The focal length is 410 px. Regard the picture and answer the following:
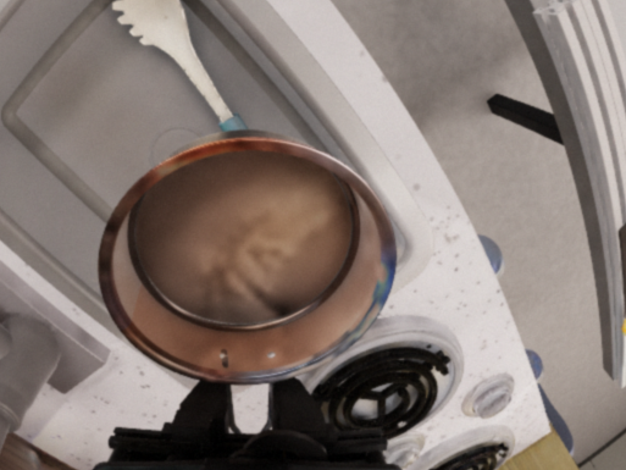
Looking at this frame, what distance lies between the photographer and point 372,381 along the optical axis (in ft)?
0.860

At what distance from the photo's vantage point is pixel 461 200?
0.954 meters

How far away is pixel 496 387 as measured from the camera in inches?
12.43

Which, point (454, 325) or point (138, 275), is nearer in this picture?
point (138, 275)

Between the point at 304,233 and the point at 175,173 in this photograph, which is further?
the point at 304,233

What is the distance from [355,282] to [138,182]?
0.299 feet

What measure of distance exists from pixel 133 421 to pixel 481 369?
0.277m

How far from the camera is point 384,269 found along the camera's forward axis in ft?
0.454

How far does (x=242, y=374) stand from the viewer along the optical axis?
0.504 ft

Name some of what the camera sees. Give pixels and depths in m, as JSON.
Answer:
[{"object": "stove knob", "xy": [496, 399], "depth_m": 0.318}, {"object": "teal-handled utensil", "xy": [153, 17], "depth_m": 0.206}, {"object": "metal pot", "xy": [200, 245], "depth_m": 0.151}]

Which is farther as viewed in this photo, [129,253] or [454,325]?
[454,325]

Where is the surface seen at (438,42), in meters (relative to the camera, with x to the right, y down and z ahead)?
(0.268, -0.393, 0.766)

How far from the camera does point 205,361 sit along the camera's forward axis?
0.500ft

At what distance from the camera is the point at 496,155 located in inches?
35.99

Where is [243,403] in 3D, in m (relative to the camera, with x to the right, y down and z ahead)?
(-0.047, 0.120, 0.275)

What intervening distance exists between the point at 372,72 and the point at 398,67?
26.13 inches

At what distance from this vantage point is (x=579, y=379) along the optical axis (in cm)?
151.6

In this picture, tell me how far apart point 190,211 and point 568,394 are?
2.013m
